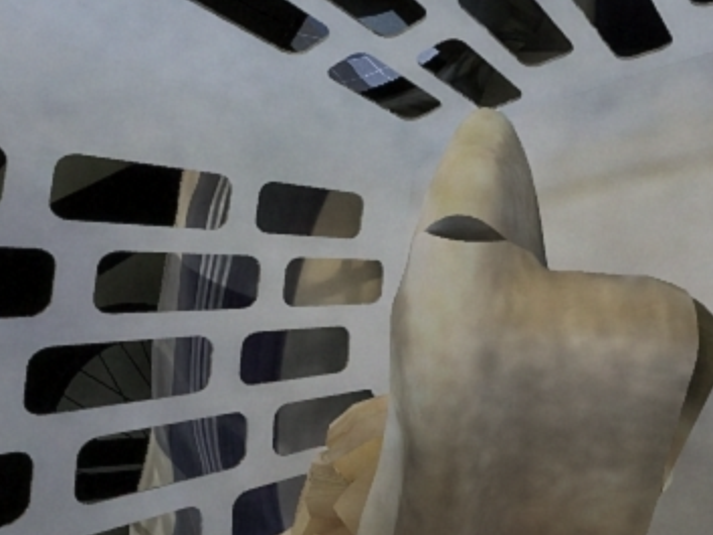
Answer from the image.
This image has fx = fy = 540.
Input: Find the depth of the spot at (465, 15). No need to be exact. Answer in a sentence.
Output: Its depth is about 7 in.
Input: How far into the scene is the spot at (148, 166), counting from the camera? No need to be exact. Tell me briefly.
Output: Around 37 in.
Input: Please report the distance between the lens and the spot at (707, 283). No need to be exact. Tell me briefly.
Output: 7 in, roughly.
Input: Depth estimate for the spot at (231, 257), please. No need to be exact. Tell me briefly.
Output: About 15 in from the camera.
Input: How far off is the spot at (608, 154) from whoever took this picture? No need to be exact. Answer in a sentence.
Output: It's about 8 in away.
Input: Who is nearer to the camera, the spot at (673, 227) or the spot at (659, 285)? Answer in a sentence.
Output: That would be the spot at (659, 285).
